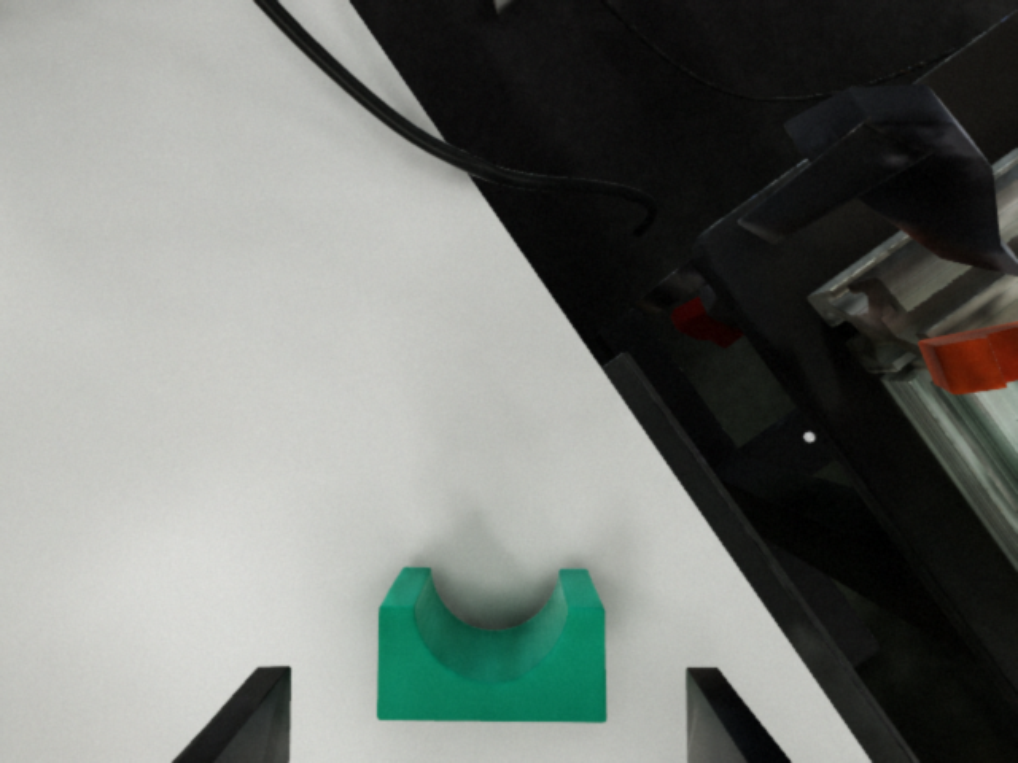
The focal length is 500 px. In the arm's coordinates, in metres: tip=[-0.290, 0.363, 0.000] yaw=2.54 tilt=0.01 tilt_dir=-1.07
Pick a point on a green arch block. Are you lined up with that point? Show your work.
Green arch block: pixel (532, 681)
Where the gripper would land: (496, 608)
Error right in the picture: about 0.011 m
Error up in the picture: about -0.005 m
Picture right, in the arm's axes = (cos(yaw), sin(yaw)) = (cos(2.54), sin(2.54)) = (-0.824, 0.566)
Picture up, in the arm's axes = (-sin(yaw), cos(yaw)) = (-0.566, -0.824)
Move = error right * picture right + error up * picture up = 0.011 * (-0.824, 0.566) + (-0.005) * (-0.566, -0.824) = (-0.006, 0.010) m
Target = tip + move = (-0.290, 0.363) + (-0.006, 0.010) = (-0.296, 0.373) m
Distance to move = sqrt((-0.006)^2 + 0.010^2) = 0.012 m
Lined up (within 0.02 m)? 0.012 < 0.02, so yes
